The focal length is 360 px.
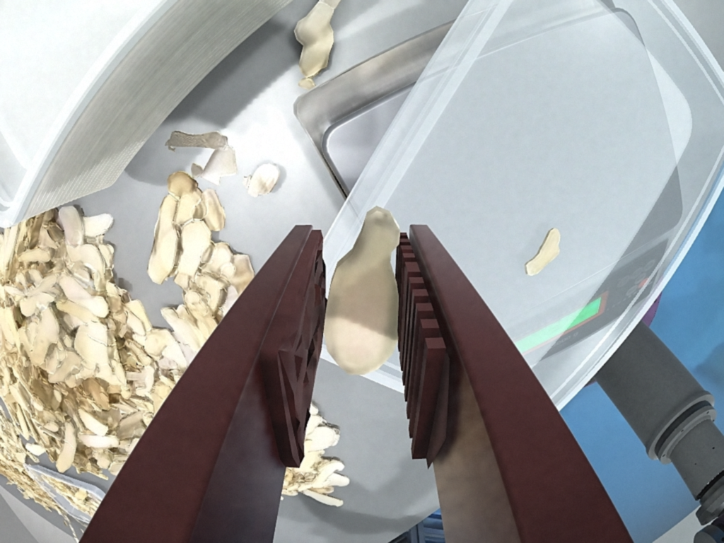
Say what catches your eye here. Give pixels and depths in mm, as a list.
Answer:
- mushroom slice (366, 345): 72 mm

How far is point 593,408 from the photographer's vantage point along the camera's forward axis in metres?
1.364

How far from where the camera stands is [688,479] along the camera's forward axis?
1.066 feet

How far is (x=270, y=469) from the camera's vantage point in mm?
36

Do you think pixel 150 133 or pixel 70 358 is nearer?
pixel 150 133

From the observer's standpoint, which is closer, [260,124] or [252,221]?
[260,124]

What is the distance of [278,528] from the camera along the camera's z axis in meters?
0.448

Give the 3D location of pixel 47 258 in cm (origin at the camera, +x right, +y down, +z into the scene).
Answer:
(-28.4, -1.2, 23.4)

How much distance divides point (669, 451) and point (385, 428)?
0.516m

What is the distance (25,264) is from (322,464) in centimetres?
37.4

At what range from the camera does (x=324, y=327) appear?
70mm

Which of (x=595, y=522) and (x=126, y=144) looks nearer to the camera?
(x=595, y=522)

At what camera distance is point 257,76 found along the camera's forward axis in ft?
0.684

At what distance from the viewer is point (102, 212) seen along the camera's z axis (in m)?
0.247

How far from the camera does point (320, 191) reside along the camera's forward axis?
242 mm

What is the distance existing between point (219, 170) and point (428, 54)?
0.162 m

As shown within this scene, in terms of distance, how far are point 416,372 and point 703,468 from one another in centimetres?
64.3

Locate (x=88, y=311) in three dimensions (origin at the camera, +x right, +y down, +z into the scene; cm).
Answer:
(-24.4, 3.6, 25.2)
